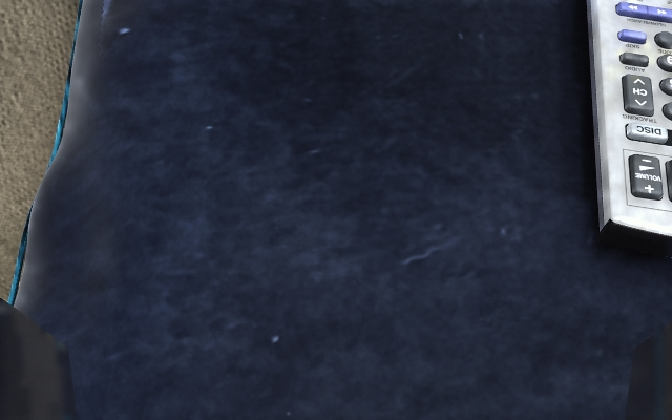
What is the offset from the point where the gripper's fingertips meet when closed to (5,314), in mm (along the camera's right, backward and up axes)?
(-37, 21, 12)

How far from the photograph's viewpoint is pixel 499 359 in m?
0.211

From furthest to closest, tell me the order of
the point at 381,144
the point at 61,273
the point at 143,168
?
the point at 61,273, the point at 143,168, the point at 381,144

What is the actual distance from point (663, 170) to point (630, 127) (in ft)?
0.047

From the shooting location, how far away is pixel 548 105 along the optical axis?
23.9 centimetres

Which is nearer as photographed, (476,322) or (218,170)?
(476,322)

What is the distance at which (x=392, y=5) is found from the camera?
25.7 centimetres

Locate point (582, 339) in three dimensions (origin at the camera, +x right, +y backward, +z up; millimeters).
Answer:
(65, -210, -34)

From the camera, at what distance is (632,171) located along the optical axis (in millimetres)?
210

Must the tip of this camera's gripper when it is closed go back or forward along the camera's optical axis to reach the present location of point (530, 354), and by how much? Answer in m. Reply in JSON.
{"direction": "forward", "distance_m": 0.105}

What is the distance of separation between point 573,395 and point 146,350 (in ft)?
0.396

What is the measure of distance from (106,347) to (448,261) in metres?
0.107

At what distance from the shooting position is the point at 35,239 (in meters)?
0.308

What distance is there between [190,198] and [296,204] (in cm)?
3.5

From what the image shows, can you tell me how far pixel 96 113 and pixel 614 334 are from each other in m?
0.193

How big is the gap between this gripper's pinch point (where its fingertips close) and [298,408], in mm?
117

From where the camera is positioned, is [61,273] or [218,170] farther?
[61,273]

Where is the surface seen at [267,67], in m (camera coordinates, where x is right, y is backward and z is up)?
(-0.022, -0.255, 0.045)

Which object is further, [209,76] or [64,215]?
[64,215]

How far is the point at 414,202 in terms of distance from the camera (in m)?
0.226

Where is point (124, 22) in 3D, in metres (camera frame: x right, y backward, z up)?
(-0.078, -0.294, 0.069)

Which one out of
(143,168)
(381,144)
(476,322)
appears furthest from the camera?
(143,168)

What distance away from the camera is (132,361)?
0.236 metres

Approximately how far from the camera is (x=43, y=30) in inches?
15.77

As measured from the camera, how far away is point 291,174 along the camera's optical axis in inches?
9.32

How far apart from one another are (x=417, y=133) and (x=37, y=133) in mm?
257

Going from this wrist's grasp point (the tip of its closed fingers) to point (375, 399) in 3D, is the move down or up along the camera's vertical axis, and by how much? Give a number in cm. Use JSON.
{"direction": "down", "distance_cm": 2.8}
